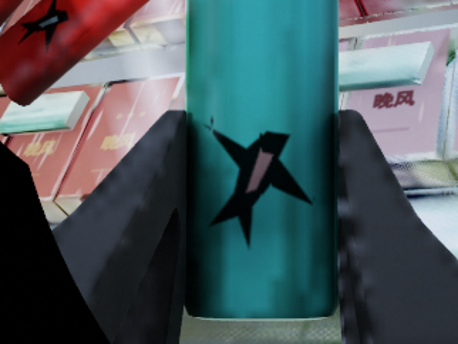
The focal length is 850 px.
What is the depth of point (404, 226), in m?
0.093
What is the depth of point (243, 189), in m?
0.125
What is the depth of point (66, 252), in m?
0.088
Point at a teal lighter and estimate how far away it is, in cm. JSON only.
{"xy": [276, 222], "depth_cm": 12.5}
